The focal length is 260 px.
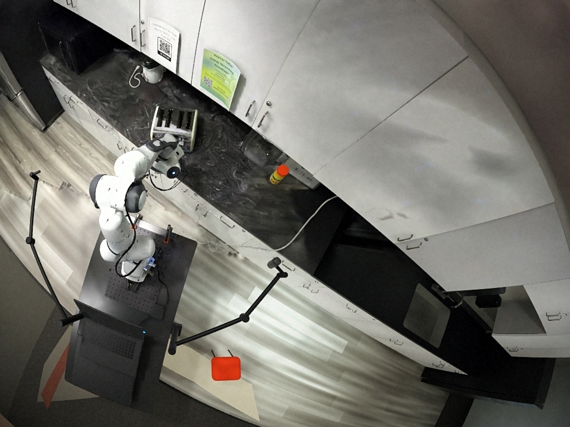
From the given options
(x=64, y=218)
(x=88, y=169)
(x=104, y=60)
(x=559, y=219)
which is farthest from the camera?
(x=88, y=169)

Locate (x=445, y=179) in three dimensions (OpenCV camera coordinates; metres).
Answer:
(0.596, -0.125, 0.837)

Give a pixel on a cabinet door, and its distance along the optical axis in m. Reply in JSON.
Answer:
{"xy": [387, 60], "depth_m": 0.619}

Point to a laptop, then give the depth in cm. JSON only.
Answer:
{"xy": [113, 343], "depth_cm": 104.4}

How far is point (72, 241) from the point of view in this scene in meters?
1.768

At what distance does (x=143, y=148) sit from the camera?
0.882m

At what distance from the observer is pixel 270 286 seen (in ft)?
3.556

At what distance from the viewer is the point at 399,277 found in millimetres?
1934

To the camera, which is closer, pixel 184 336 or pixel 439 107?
pixel 439 107

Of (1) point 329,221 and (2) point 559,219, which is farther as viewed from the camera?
(1) point 329,221

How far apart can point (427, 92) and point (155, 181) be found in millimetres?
1956

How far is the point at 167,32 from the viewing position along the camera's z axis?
35.47 inches

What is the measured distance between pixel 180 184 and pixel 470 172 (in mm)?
1578

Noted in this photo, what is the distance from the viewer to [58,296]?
1596 millimetres

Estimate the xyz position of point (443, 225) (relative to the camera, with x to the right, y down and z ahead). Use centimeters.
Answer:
(71.8, 5.4, 103.3)

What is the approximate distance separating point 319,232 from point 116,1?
6.164ft

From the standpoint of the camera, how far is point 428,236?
1.164 metres

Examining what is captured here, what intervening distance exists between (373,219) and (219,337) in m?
1.676

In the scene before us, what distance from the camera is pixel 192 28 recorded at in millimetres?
837
